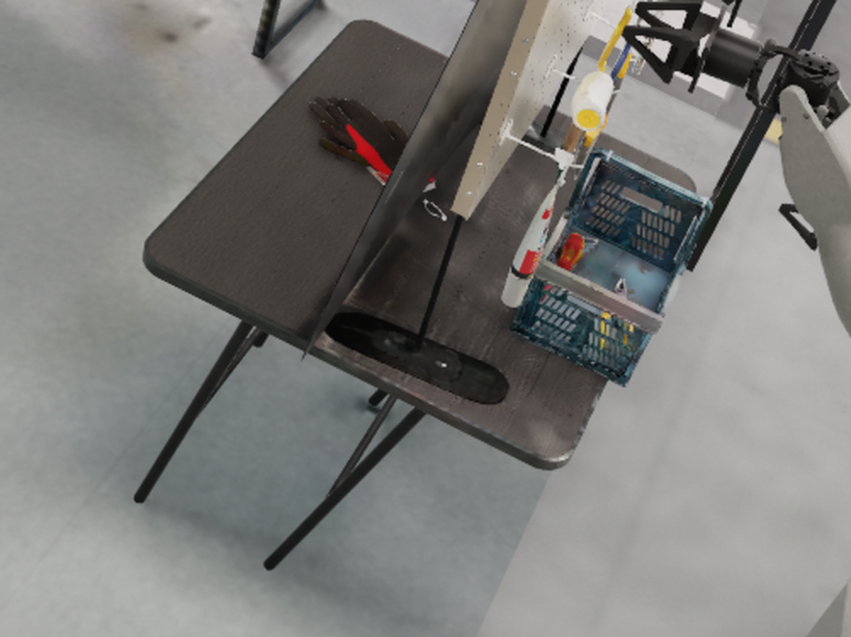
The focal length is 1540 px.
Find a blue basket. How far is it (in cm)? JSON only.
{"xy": [649, 303], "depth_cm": 241.3}
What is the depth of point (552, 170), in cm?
258.3
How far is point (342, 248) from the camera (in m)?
2.294
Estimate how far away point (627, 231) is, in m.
2.460
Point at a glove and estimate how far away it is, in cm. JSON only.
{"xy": [347, 119], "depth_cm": 249.1}
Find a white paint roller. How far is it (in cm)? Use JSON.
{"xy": [597, 84], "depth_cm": 187.9}
